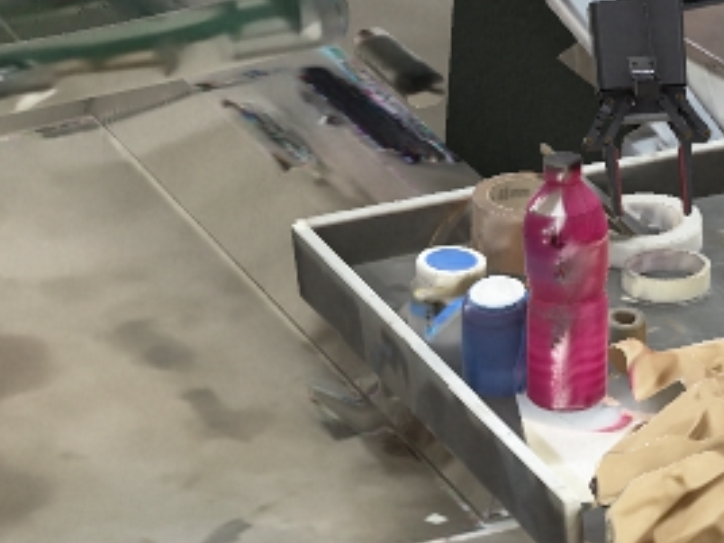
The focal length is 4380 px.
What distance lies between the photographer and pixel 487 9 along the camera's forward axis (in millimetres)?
6182

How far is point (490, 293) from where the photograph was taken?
4370 mm

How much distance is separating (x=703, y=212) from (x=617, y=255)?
173mm

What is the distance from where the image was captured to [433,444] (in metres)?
5.872

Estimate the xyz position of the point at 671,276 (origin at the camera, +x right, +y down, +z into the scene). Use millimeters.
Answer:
(328, 6, 4644)

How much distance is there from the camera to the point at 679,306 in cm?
457.7

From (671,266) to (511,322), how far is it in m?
0.359

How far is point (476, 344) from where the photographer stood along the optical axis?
14.341 ft

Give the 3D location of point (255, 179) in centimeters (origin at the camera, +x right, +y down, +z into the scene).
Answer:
(-15.6, -13.4, 640.6)

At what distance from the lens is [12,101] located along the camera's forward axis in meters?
5.944

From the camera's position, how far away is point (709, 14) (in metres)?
5.346

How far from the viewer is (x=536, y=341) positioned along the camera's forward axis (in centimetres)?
433.6

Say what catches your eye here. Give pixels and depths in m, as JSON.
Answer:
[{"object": "pink plastic bottle", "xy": [552, 374], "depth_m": 4.338}, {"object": "thin off-white ring", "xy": [690, 285], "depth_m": 4.577}]

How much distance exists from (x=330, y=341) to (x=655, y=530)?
217.1 centimetres
